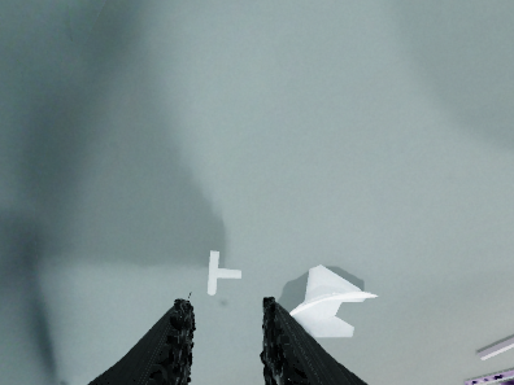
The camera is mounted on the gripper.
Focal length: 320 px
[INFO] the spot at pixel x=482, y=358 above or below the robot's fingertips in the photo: Below
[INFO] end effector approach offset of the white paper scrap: 2.0cm
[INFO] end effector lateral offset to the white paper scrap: Right by 3.6cm
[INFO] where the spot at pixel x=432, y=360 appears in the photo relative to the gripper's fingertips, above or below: Below
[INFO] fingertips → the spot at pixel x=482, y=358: 13.0cm
